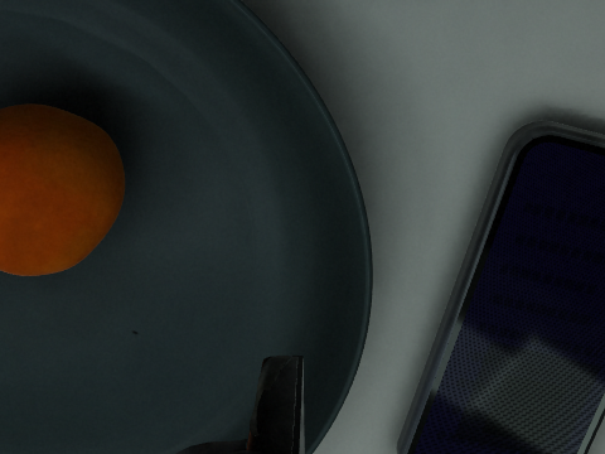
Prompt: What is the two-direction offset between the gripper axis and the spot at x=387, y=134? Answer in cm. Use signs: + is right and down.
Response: (-0.6, -1.9)

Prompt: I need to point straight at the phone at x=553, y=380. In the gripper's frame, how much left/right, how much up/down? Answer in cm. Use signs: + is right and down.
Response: (5.9, 7.4)

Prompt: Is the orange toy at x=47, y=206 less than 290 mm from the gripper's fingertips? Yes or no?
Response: Yes.

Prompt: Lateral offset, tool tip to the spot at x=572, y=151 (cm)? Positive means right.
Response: 5.6

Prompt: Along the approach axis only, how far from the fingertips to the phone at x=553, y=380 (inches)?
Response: 6.6

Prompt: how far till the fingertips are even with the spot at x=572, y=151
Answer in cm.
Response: 15.7

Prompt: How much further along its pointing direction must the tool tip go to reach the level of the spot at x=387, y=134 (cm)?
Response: 16.7

